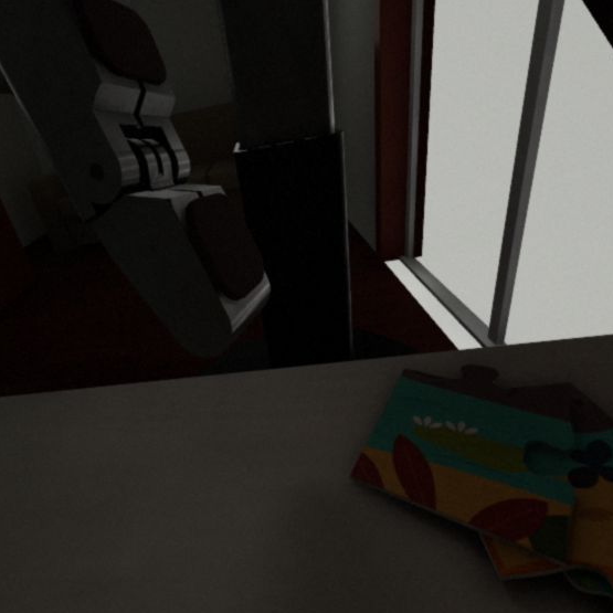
What's the camera depth reading for point (328, 253)? -> approx. 21.1 in
Out of point (170, 202) and point (528, 515), which one is the farther away? -> point (528, 515)
Would you say point (361, 419) is behind point (175, 221), depth-wise, from the camera's view? -> yes
